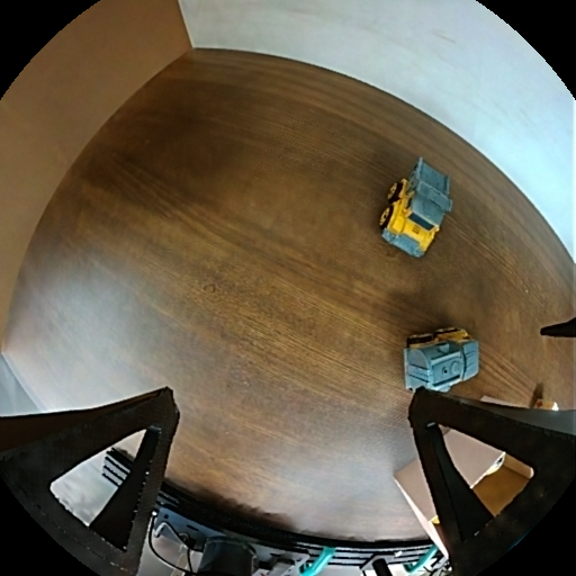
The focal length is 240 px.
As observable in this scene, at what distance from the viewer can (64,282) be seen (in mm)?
241

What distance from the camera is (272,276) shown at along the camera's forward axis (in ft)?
0.84

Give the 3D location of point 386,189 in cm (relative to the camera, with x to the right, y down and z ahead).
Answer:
(13.2, -13.2, 28.1)

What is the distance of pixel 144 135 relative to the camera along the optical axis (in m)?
0.28

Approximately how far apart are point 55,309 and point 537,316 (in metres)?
0.83

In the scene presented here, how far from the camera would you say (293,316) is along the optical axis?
252 mm

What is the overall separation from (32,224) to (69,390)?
307 mm

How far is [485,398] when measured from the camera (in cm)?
23.7

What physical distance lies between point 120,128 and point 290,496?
63.3 cm

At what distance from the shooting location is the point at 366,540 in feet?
0.67

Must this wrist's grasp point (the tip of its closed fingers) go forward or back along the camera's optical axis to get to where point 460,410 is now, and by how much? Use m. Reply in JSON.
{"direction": "back", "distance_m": 0.029}

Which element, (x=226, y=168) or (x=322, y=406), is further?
(x=226, y=168)

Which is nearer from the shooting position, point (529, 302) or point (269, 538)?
point (269, 538)

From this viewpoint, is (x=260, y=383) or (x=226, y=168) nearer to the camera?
(x=260, y=383)

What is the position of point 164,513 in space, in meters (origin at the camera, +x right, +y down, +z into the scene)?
(-0.148, 0.271, 0.163)

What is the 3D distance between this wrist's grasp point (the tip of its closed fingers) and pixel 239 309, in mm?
182

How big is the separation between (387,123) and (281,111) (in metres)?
0.17

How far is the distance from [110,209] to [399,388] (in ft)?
1.48

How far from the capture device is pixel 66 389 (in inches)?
8.61

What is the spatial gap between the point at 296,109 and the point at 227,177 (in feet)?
0.54

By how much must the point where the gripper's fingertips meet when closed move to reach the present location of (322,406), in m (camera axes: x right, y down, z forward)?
(0.035, 0.086, 0.161)

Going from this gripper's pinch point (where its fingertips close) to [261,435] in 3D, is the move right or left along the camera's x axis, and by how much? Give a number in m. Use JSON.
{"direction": "left", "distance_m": 0.033}

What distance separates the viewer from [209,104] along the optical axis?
29.3cm

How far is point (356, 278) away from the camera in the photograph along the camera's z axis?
0.26m

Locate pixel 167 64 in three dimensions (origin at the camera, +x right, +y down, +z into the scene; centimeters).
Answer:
(-27.3, -50.4, 31.2)
